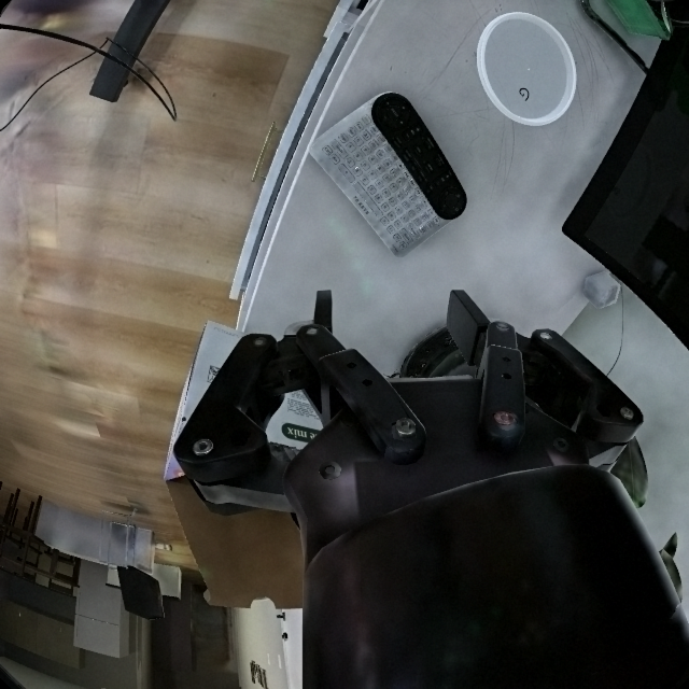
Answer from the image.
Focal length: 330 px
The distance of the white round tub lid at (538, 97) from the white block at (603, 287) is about 0.270 m.
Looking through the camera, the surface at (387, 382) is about 0.087 m away.
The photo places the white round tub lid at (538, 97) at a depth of 0.220 m.
